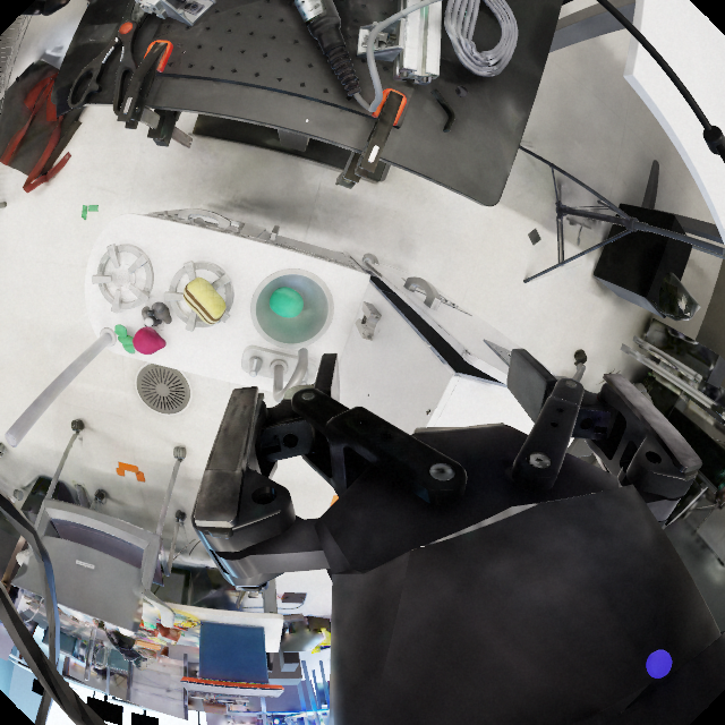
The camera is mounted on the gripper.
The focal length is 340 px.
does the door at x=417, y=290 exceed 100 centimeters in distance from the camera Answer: No.
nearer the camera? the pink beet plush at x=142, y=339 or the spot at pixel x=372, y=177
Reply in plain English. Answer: The pink beet plush at x=142, y=339 is nearer.
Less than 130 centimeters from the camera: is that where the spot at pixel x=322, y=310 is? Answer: Yes.
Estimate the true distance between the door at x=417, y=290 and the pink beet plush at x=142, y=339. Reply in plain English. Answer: roughly 53.1 centimeters
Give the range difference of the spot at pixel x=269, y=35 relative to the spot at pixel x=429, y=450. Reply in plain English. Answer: Close to 14.4 centimeters.
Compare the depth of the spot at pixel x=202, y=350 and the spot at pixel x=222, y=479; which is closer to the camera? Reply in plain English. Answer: It's the spot at pixel x=222, y=479.
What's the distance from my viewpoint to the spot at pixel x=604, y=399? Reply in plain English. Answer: 10.6 centimeters, roughly.
